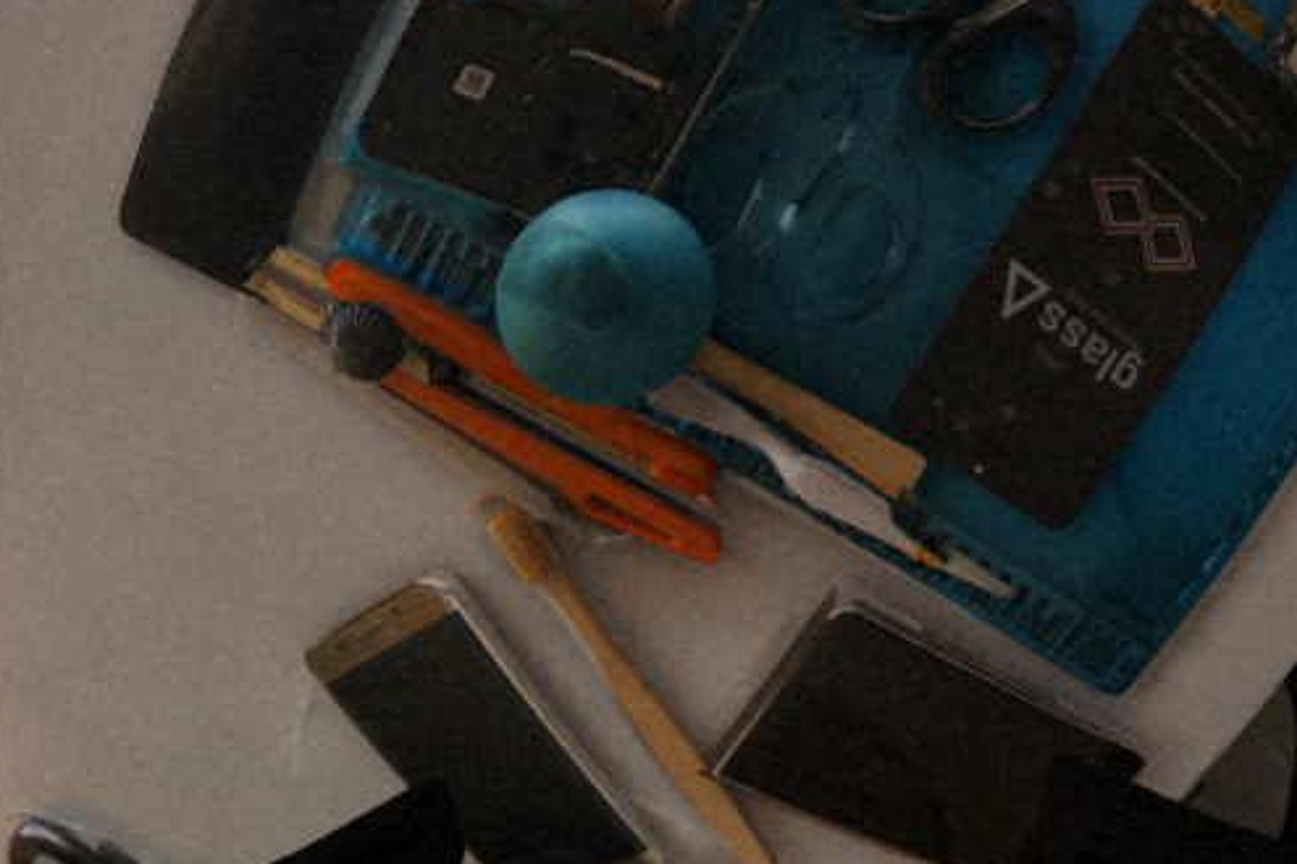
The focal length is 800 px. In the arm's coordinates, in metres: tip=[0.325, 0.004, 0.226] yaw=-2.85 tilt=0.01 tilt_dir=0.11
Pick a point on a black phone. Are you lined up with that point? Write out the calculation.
Black phone: at (946, 734)
Going straight down, the gripper lands at: (741, 503)
Error right in the image ≈ 0.066 m
Error up in the image ≈ -0.076 m
Image right, in the arm's axes = (cos(yaw), sin(yaw)) = (cos(-2.85), sin(-2.85)) = (-0.958, -0.287)
Image up, in the arm's axes = (-sin(yaw), cos(yaw)) = (0.287, -0.958)
Move = error right · image right + error up · image up = 0.066 · (-0.958, -0.287) + (-0.076) · (0.287, -0.958) = (-0.085, 0.054) m
Target = tip + move = (0.325, 0.004) + (-0.085, 0.054) = (0.240, 0.058) m
Length of the move = √((-0.085)² + 0.054²) = 0.101 m
Lined up (within 0.02 m)? 0.101 ≥ 0.02, so no
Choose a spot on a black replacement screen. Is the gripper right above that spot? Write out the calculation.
Black replacement screen: at (1180, 166)
Going straight down, the gripper lands at: (741, 503)
Error right in the image ≈ 0.131 m
Error up in the image ≈ 0.106 m
Image right, in the arm's axes = (cos(yaw), sin(yaw)) = (cos(-2.85), sin(-2.85)) = (-0.958, -0.287)
Image up, in the arm's axes = (-sin(yaw), cos(yaw)) = (0.287, -0.958)
Move = error right · image right + error up · image up = 0.131 · (-0.958, -0.287) + 0.106 · (0.287, -0.958) = (-0.095, -0.139) m
Target = tip + move = (0.325, 0.004) + (-0.095, -0.139) = (0.230, -0.135) m
Length of the move = √((-0.095)² + (-0.139)²) = 0.168 m
Lined up (within 0.02 m)? 0.168 ≥ 0.02, so no
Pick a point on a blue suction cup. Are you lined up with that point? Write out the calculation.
Blue suction cup: at (649, 287)
Going straight down, the gripper lands at: (741, 503)
Error right in the image ≈ -0.021 m
Error up in the image ≈ 0.067 m
Image right, in the arm's axes = (cos(yaw), sin(yaw)) = (cos(-2.85), sin(-2.85)) = (-0.958, -0.287)
Image up, in the arm's axes = (-sin(yaw), cos(yaw)) = (0.287, -0.958)
Move = error right · image right + error up · image up = -0.021 · (-0.958, -0.287) + 0.067 · (0.287, -0.958) = (0.039, -0.058) m
Target = tip + move = (0.325, 0.004) + (0.039, -0.058) = (0.364, -0.054) m
Length of the move = √(0.039² + (-0.058)²) = 0.070 m
Lined up (within 0.02 m)? 0.070 ≥ 0.02, so no
